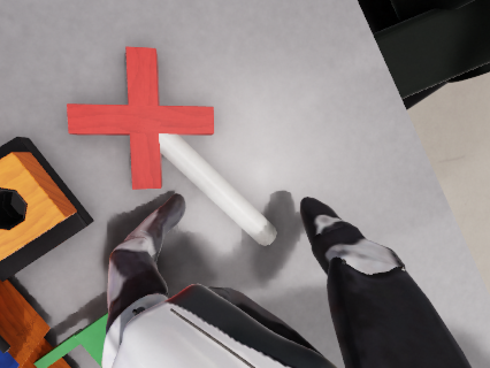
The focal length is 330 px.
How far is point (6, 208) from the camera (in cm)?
14.2
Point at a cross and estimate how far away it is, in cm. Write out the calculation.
Pixel: (145, 133)
Endpoints: (125, 104), (264, 245)
Size in pixels = √((264 − 125)² + (245 − 104)²) = 198 px
Actual size ≈ 9.5 cm
Depth = focal length × actual size ÷ size in pixels = 330 × 9.5 ÷ 198 = 15.8 cm
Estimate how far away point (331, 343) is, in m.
0.194
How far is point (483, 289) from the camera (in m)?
0.214
